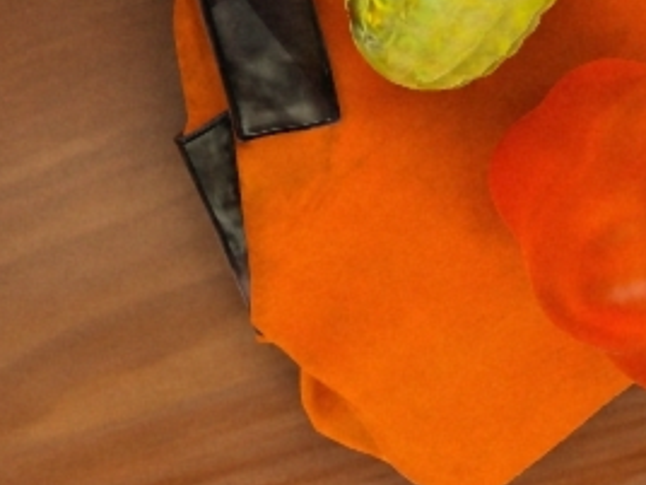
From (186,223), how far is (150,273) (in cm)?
1.5

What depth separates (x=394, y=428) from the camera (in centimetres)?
21.4

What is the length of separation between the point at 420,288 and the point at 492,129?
1.36 inches

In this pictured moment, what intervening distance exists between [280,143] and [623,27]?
64 mm

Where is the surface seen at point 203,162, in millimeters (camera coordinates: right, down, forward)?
(-23, -15, 183)

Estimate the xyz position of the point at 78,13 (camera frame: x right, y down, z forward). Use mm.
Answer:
(-48, -45, 184)

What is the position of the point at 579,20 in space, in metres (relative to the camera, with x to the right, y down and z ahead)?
(0.045, -0.039, 0.179)

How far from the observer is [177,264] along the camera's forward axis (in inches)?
8.33

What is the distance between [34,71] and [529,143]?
0.313 ft

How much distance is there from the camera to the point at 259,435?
0.774 ft

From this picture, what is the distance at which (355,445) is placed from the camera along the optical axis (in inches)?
8.79

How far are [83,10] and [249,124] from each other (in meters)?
0.042

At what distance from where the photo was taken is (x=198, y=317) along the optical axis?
0.717 feet

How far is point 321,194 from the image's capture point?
0.181 m

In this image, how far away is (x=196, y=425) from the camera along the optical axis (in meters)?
0.232

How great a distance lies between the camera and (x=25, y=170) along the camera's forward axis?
197 millimetres

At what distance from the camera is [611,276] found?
0.458 feet
